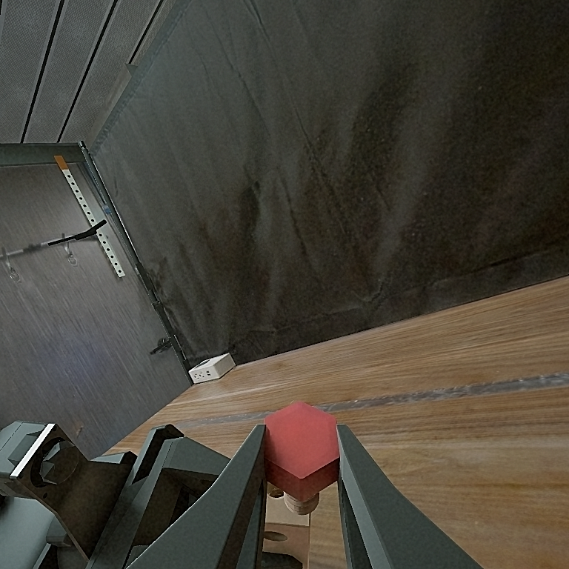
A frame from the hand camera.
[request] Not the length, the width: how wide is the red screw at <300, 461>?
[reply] 2.1cm.
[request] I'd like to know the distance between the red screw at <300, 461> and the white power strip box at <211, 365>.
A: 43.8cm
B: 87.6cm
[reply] B
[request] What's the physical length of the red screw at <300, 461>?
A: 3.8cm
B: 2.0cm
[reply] A
